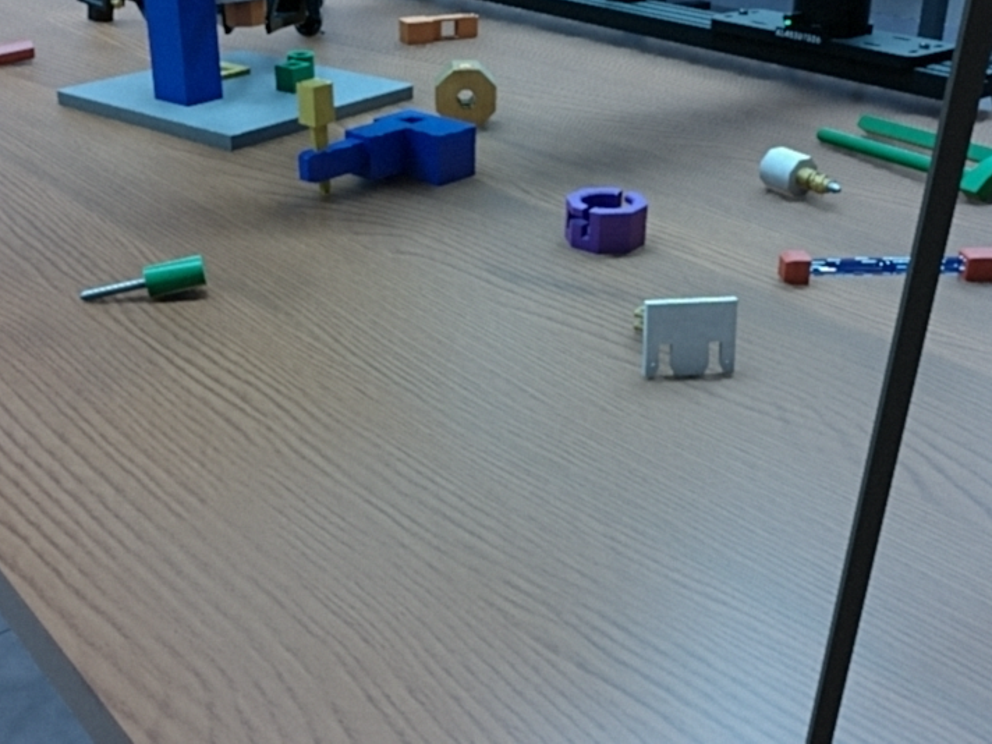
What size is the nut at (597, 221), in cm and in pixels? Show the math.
Actual size ≈ 4.4 cm
Opposite edges: (566, 221), (646, 221)
Size in the image = 646 − 566 = 80 px
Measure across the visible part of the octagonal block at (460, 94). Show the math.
Actual size ≈ 4.5 cm
Opposite edges: (435, 94), (497, 94)
Size in the image = 497 − 435 = 62 px
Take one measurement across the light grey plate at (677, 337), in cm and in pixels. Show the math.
Actual size ≈ 4.0 cm
Opposite edges: (643, 339), (735, 334)
Size in the image = √((735 − 643)² + (339 − 334)²) = 92 px
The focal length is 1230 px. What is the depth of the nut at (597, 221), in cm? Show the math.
Depth = focal length × actual size / size in the image = 1230 × 4.4 / 80 = 67.7 cm
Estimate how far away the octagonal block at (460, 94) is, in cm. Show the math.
Depth = focal length × actual size / size in the image = 1230 × 4.5 / 62 = 89.3 cm
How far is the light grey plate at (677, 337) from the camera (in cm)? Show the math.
Depth = focal length × actual size / size in the image = 1230 × 4.0 / 92 = 53.5 cm
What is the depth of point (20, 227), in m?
0.701
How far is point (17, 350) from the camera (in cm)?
55.4
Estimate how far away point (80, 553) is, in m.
0.411
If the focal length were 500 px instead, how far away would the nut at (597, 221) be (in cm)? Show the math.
Depth = focal length × actual size / size in the image = 500 × 4.4 / 80 = 27.5 cm
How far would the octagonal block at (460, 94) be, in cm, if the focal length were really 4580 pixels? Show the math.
Depth = focal length × actual size / size in the image = 4580 × 4.5 / 62 = 332.4 cm
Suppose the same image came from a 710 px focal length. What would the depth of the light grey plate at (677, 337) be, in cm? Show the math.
Depth = focal length × actual size / size in the image = 710 × 4.0 / 92 = 30.9 cm
